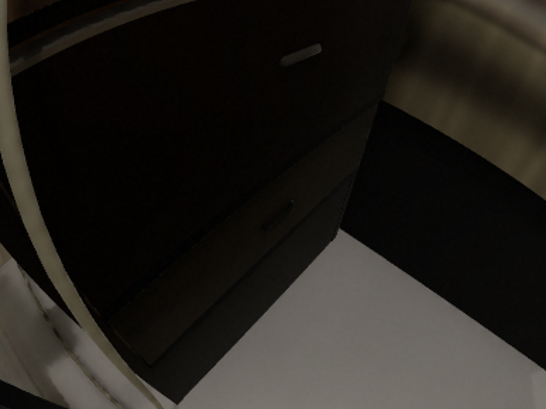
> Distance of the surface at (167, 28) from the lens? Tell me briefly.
14.3 centimetres or so.
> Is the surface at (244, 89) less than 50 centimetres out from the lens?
Yep.
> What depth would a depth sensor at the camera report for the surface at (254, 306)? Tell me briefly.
Close to 51.7 centimetres.
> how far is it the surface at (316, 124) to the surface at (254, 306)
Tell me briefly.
Estimated: 31.0 centimetres.
